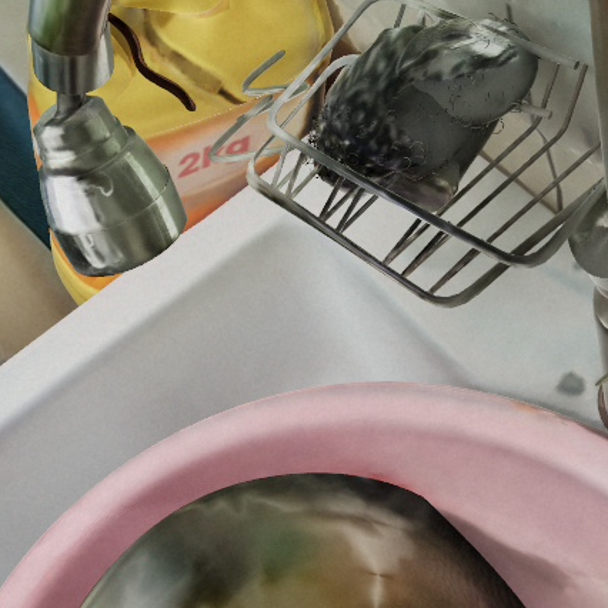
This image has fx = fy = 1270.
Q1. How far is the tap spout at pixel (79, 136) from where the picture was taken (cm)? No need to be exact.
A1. 38 cm.

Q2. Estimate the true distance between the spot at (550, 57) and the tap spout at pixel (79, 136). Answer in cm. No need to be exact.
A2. 19 cm.

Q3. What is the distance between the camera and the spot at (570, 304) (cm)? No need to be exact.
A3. 59 cm.

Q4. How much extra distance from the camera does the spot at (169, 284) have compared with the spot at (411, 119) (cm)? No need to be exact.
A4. 18 cm.

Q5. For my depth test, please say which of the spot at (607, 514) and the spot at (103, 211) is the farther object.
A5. The spot at (607, 514).

